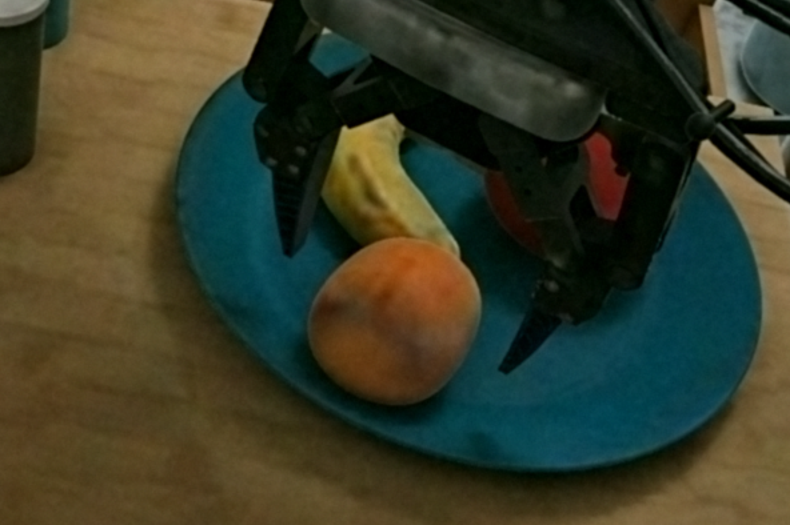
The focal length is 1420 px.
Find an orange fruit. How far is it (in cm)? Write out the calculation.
Pixel: (403, 357)
Edge pixels: (335, 382), (458, 259)
Size in pixels = √((458 - 335)² + (382 - 259)²) = 174 px
Actual size ≈ 6.9 cm
Depth = focal length × actual size / size in pixels = 1420 × 6.9 / 174 = 56.3 cm
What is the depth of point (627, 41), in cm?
35.3
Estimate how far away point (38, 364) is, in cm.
53.8
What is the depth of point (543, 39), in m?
0.353
